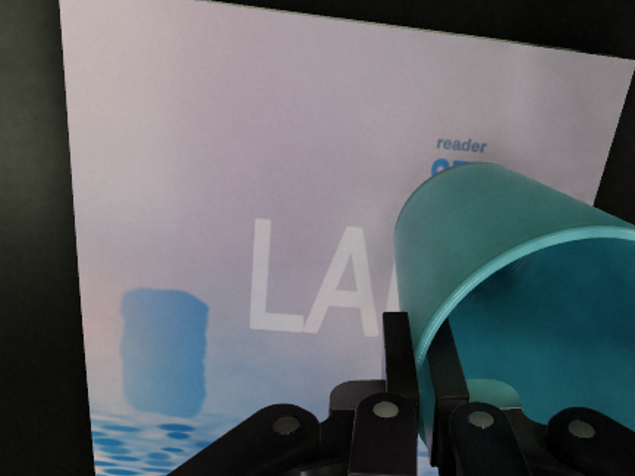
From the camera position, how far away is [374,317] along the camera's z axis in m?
0.265

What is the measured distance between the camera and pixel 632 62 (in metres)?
0.230

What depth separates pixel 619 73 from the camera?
232 mm

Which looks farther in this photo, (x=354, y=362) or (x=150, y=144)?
(x=354, y=362)

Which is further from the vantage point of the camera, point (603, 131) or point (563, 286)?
point (603, 131)

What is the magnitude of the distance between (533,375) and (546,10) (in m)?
0.146

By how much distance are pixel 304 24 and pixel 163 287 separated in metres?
0.120

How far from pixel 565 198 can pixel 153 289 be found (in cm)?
17.3

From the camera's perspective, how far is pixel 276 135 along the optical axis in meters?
0.236

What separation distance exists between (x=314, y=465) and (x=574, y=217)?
0.257 ft

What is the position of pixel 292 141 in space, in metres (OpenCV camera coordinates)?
(-0.009, -0.036, 0.237)

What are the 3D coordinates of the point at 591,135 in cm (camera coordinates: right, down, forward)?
(11.1, -4.1, 24.0)

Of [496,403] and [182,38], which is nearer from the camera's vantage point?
[496,403]

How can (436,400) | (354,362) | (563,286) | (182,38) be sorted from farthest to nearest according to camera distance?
(354,362)
(182,38)
(563,286)
(436,400)

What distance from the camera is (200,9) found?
22.1cm

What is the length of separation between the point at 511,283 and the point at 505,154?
0.055 meters

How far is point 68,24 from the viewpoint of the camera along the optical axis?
225mm

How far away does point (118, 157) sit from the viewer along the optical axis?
24.0 cm

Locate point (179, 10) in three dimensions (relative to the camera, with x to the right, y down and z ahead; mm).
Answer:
(-47, -78, 221)

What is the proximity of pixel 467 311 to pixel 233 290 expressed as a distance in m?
0.099

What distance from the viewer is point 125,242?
252 mm

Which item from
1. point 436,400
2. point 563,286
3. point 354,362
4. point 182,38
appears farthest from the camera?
point 354,362

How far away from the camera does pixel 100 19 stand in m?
0.224
